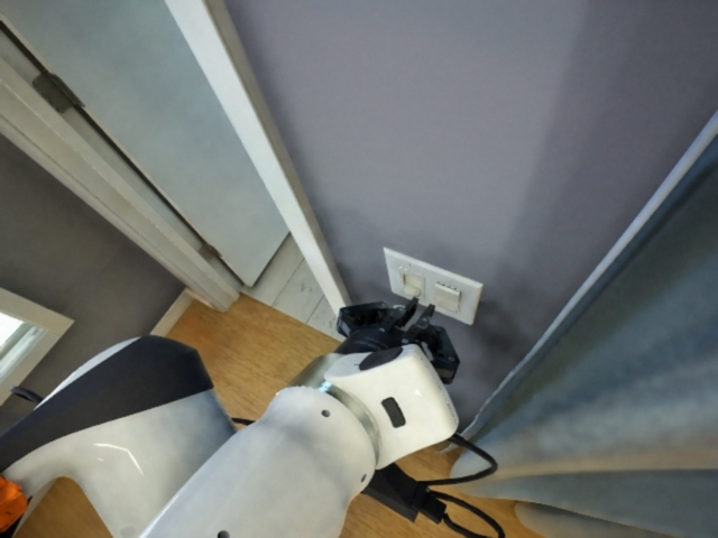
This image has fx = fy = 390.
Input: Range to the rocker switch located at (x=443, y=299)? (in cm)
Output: about 46.8 cm
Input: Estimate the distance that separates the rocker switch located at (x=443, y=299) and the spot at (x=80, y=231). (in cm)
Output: about 133.7 cm
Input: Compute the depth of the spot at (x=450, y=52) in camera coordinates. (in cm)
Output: about 21.0 cm
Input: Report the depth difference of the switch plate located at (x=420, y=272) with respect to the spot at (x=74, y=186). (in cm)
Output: about -61.5 cm
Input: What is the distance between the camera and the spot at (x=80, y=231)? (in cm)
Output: about 129.8 cm
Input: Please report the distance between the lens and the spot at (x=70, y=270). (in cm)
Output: about 131.9 cm
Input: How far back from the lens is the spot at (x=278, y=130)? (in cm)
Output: about 35.1 cm
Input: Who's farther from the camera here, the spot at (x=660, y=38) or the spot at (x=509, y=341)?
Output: the spot at (x=509, y=341)
